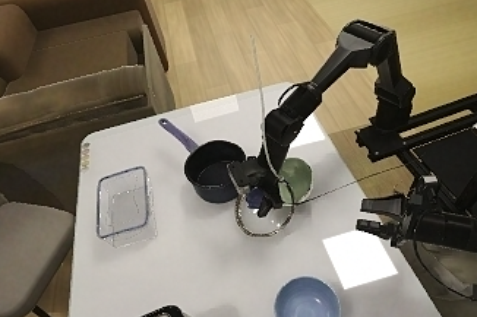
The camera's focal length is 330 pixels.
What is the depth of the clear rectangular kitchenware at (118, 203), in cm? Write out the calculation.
True size ≈ 14.5 cm
Edge pixels: (96, 203), (153, 203)
Size in pixels = 153 - 96 = 57 px
Distance from the camera = focal length * true size / size in pixels = 330 * 14.5 / 57 = 83.9 cm
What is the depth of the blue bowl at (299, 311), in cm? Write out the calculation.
True size ≈ 13.5 cm
Edge pixels: (273, 310), (340, 310)
Size in pixels = 340 - 273 = 67 px
Distance from the camera = focal length * true size / size in pixels = 330 * 13.5 / 67 = 66.5 cm
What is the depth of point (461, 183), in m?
0.921
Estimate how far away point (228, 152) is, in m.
0.930
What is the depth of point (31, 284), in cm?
111.7
